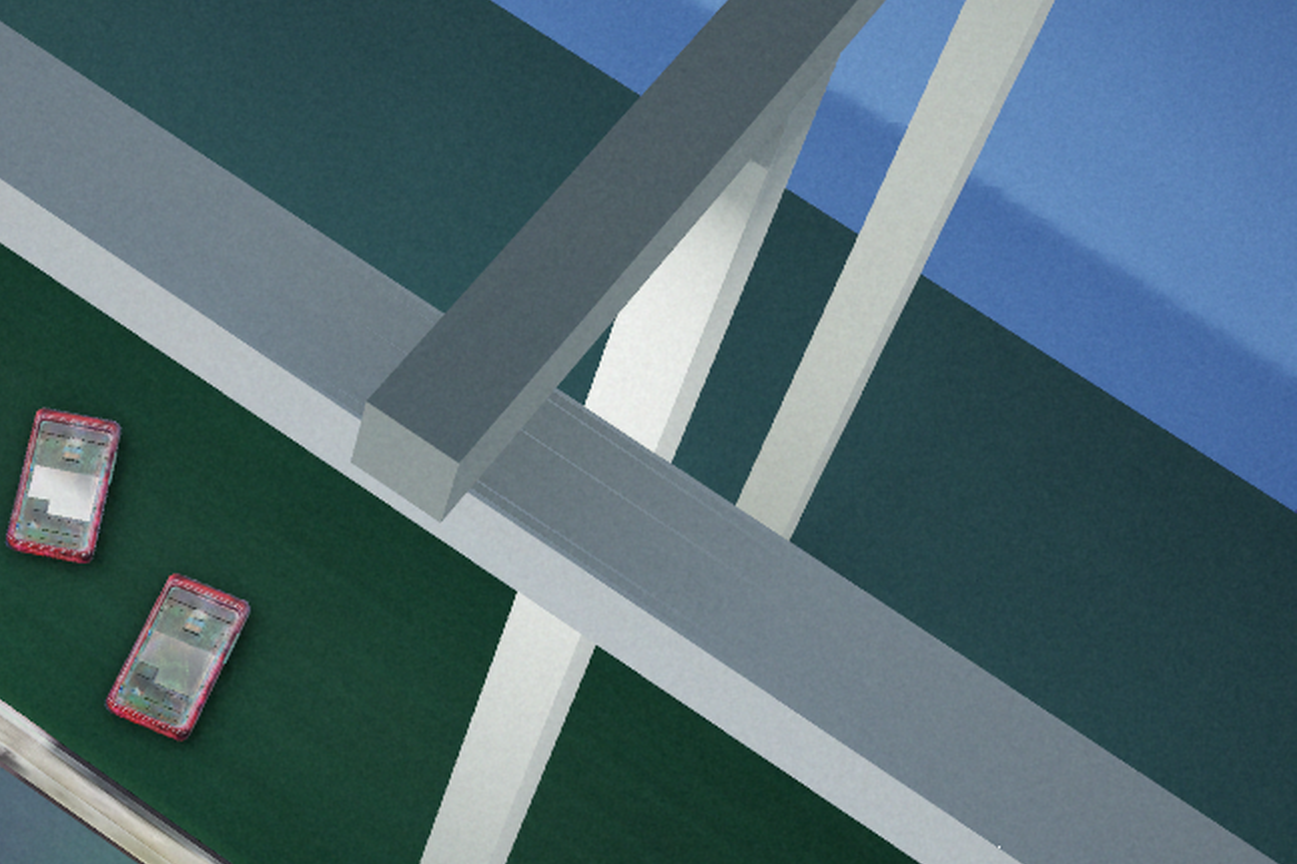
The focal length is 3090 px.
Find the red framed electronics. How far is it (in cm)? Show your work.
Pixel: (71, 450)
Endpoints: (20, 475), (105, 495)
Size in the image = sqrt((105 - 20)^2 + (495 - 475)^2) = 87 px
True size ≈ 6.5 cm
Distance = focal length * true size / size in the image = 3090 * 6.5 / 87 = 230.9 cm
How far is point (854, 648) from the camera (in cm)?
111.5
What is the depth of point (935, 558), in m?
2.39
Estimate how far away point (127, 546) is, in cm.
227.0
